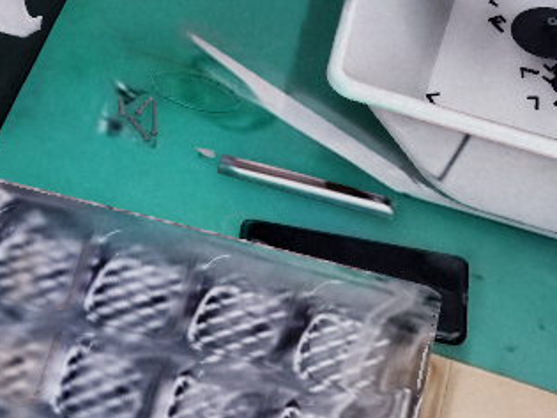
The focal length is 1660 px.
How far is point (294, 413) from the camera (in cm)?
107.1
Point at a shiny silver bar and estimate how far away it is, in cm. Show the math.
Pixel: (366, 206)
Opposite edges: (219, 163), (394, 210)
Size in the image = sqrt((394 - 219)^2 + (210 - 163)^2) = 181 px
Physical size: about 13.6 cm
Depth = focal length * physical size / size in the image = 1660 * 13.6 / 181 = 124.7 cm
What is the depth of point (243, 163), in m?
1.269
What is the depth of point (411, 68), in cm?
132.4
